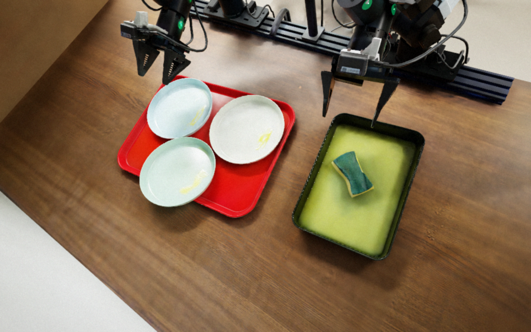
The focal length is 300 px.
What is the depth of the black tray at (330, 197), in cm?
61.1
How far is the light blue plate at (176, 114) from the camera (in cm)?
79.3
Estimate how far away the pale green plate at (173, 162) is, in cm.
68.9
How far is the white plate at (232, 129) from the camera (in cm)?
74.2
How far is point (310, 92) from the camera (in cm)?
73.4
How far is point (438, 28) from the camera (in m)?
0.564
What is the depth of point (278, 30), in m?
0.817
